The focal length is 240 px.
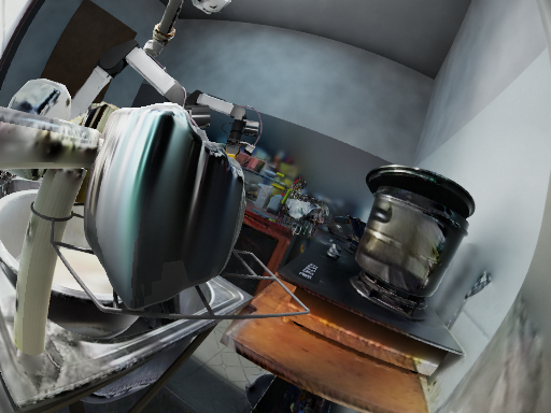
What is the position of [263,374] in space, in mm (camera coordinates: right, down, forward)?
(-60, 810, 963)

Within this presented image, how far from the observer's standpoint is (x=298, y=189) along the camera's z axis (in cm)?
135.5

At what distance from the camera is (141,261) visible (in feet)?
0.257

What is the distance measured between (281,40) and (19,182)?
7.915ft

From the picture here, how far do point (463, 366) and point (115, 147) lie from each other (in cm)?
56.8

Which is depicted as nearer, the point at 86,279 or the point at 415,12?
the point at 86,279

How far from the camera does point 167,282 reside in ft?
0.307

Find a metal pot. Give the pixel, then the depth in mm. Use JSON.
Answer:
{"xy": [403, 226], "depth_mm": 407}

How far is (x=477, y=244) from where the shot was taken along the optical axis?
1.447 ft

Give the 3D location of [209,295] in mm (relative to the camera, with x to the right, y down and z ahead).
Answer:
(-115, 154, 388)

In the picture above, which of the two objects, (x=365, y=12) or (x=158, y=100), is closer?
(x=365, y=12)

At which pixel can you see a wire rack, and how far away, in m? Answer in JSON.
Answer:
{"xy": [99, 305], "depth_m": 0.074}

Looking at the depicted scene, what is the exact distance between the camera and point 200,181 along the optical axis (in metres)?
0.113

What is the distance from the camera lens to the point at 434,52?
1.383 meters

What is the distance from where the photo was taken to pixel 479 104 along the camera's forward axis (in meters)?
0.623

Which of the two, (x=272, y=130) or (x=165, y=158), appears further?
(x=272, y=130)

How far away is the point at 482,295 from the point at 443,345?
14.1 cm

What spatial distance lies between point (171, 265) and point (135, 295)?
0.073 feet

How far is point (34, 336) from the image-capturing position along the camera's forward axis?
9.5 cm
